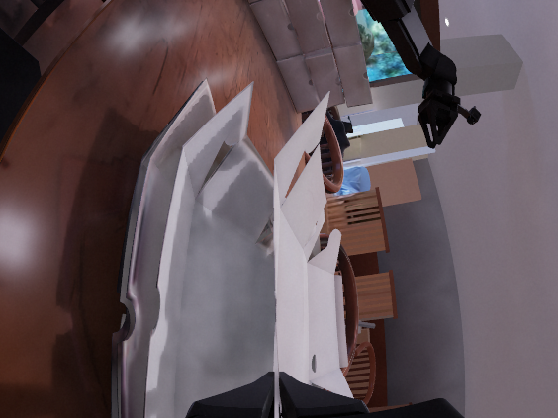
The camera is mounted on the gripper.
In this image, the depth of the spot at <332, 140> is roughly 1.519 m.
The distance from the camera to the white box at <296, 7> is 0.502 m.
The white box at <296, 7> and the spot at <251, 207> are 0.484 m apart.
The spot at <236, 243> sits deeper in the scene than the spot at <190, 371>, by 0.092 m.
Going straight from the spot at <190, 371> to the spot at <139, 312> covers 0.078 m.
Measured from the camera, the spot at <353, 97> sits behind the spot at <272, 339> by 0.368 m.
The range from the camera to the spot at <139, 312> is 0.120 m.
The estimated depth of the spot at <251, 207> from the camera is 0.269 m.
